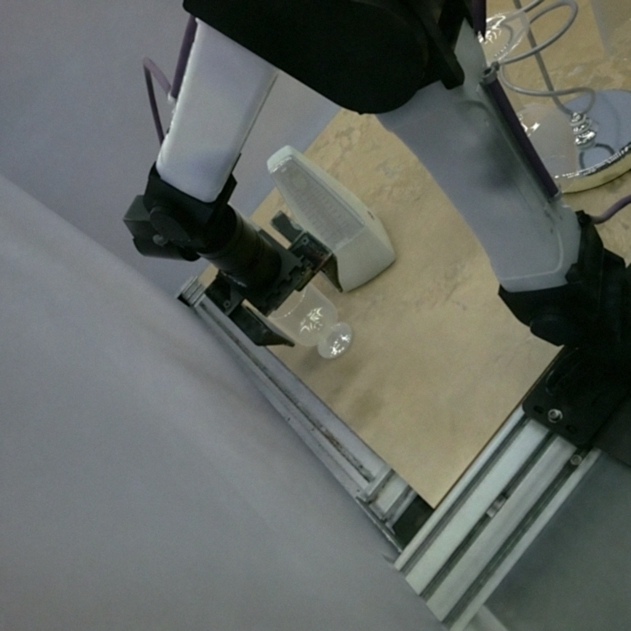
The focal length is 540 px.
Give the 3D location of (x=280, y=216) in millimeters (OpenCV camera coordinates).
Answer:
(-43, -120, 660)

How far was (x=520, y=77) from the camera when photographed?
32.04 inches

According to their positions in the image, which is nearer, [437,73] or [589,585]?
[437,73]

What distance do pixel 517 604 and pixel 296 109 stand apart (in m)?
0.943

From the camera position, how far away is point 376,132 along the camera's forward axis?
3.196 ft

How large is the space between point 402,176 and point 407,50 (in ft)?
2.011

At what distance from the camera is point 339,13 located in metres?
0.254

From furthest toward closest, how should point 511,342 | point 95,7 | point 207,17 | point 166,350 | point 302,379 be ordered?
point 95,7
point 302,379
point 166,350
point 511,342
point 207,17

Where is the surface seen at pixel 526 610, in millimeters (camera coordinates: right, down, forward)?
(170, 237, 438)

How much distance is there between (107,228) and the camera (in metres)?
1.002

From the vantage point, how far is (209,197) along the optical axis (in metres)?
0.445

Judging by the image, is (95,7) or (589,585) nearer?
(589,585)

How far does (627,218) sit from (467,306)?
190 millimetres

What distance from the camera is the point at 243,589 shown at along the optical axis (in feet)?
0.894

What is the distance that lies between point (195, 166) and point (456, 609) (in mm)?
437

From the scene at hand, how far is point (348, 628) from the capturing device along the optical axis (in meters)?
0.323

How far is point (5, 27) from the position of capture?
822mm
